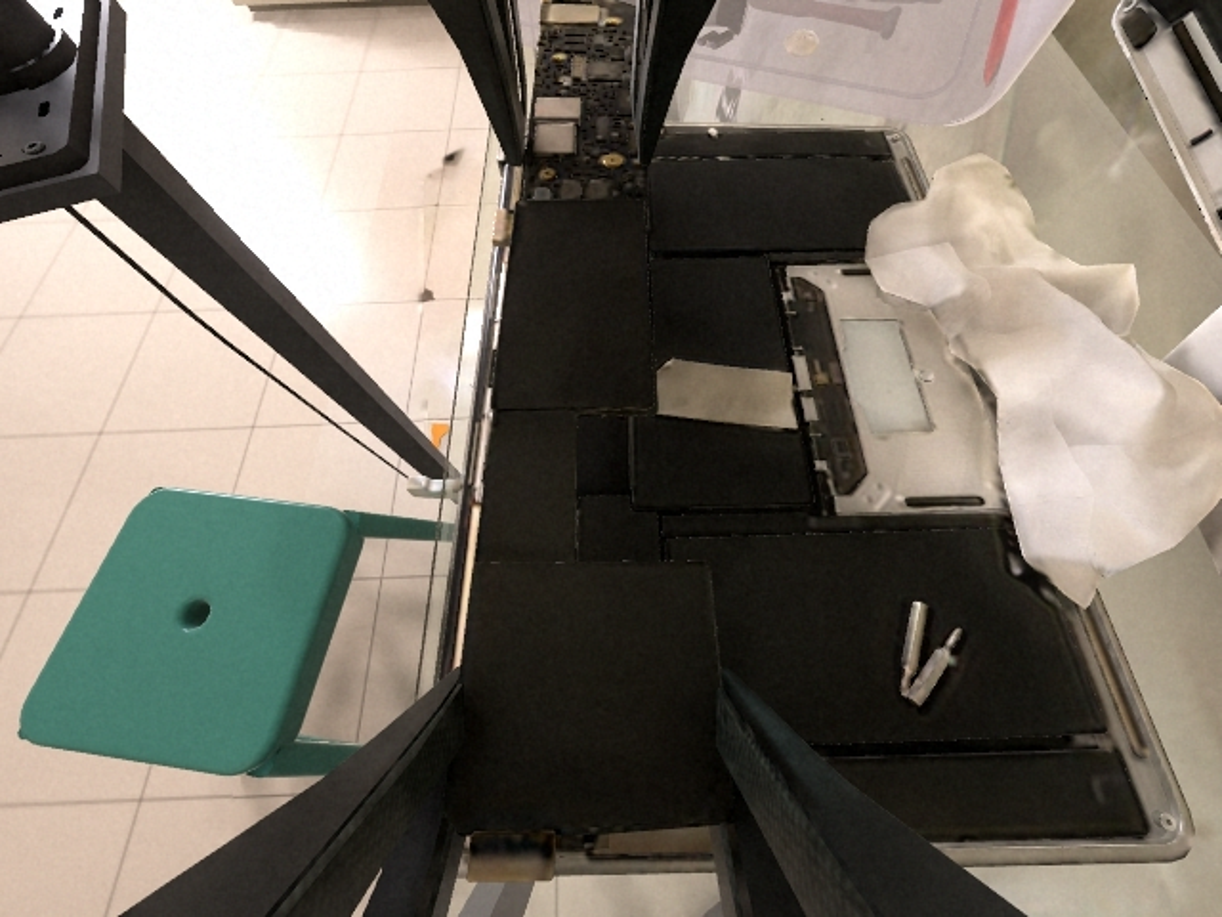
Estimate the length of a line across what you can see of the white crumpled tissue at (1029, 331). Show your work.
True span ≈ 17.4 cm
Opposite edges: (933, 177), (1165, 550)
Span in pixels = √((1165 - 933)² + (550 - 177)²) = 439 px
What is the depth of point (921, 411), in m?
0.169
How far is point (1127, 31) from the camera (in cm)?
17.2
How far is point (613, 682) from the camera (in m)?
0.079
